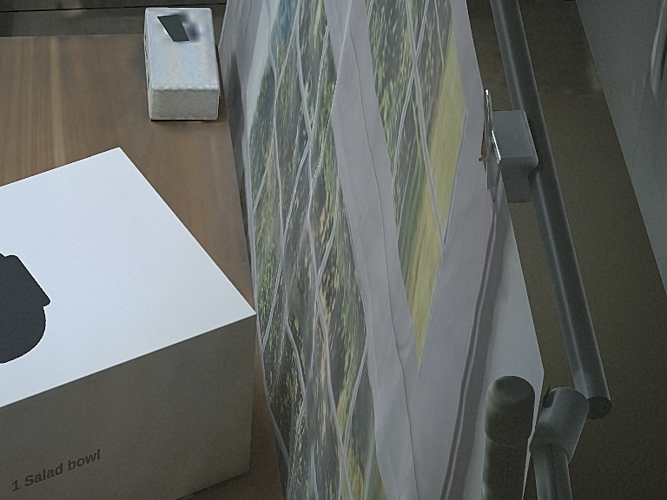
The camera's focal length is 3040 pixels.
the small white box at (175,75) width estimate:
8 centimeters
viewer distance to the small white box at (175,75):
315 centimeters
